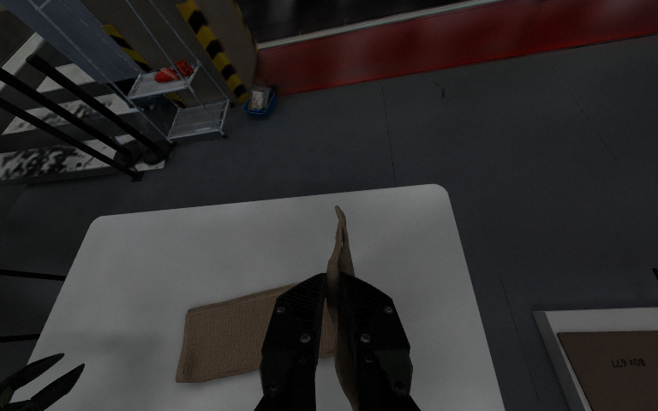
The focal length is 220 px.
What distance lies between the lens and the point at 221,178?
5.987 ft

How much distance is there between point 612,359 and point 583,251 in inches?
19.41

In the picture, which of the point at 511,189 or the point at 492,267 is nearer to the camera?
the point at 492,267

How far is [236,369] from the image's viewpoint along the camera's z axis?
0.515 m

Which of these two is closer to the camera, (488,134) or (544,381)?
(544,381)

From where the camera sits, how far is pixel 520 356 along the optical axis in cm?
103.1

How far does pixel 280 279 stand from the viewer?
59.3cm

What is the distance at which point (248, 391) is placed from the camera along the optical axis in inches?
19.81

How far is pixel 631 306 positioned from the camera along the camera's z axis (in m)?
1.032

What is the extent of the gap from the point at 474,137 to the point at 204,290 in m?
1.790

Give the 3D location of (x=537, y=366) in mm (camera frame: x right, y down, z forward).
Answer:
(941, 728, 1005)

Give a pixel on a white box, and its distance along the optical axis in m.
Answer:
(568, 318), 0.981 m

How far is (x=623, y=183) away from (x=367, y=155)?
1449 mm

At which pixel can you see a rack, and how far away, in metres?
[157,41], 1.374 metres

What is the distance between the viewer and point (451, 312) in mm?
495

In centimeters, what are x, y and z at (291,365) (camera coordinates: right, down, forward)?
(-1.6, 6.8, 9.5)

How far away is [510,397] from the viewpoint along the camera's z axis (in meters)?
0.981

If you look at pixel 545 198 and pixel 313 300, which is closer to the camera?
pixel 313 300

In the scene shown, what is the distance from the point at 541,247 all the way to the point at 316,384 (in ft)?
4.519
